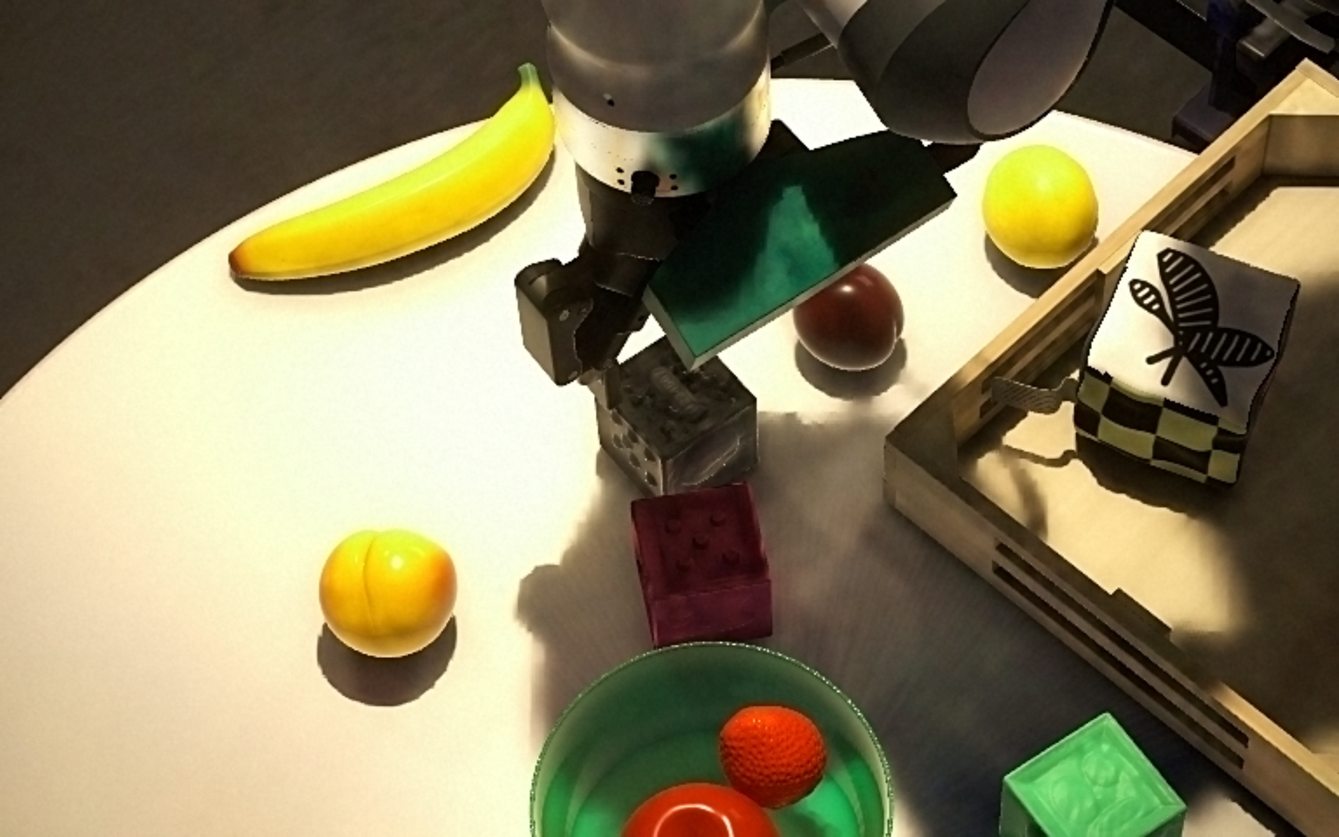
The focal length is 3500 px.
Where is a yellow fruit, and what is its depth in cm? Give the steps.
Position in the image: (1052, 197)
Edge pixels: (1039, 145), (1039, 268)
Apparent span = 268 - 145 = 123 px
Real span ≈ 5.9 cm
Distance from the camera = focal length * real span / apparent span = 3500 * 5.9 / 123 = 167.9 cm
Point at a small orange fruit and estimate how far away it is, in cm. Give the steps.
Position in the image: (768, 750)
Edge pixels: (718, 758), (825, 758)
Apparent span = 825 - 718 = 107 px
Real span ≈ 4.6 cm
Distance from the camera = focal length * real span / apparent span = 3500 * 4.6 / 107 = 150.5 cm
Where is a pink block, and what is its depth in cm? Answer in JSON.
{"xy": [729, 585], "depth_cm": 154.9}
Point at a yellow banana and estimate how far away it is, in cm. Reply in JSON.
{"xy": [489, 187], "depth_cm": 170.3}
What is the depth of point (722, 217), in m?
1.40
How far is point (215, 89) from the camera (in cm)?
314.5
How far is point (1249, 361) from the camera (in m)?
1.57
